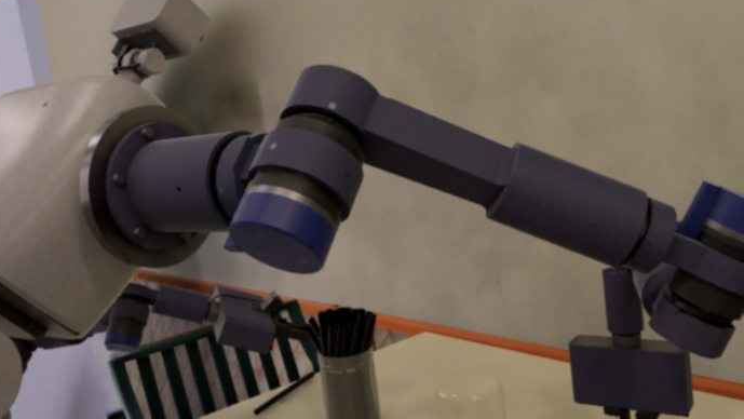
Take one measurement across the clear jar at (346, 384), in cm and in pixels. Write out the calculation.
Actual size ≈ 9.3 cm
Edges: (321, 388), (376, 381)
Apparent size = √((376 − 321)² + (388 − 381)²) = 55 px
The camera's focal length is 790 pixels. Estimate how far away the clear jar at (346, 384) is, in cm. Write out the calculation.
Depth = focal length × actual size ÷ apparent size = 790 × 9.3 ÷ 55 = 133.6 cm
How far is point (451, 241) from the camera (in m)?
1.777
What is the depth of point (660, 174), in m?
1.352
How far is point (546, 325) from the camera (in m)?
1.601
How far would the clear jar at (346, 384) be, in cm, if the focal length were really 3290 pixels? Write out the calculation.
Depth = focal length × actual size ÷ apparent size = 3290 × 9.3 ÷ 55 = 556.3 cm
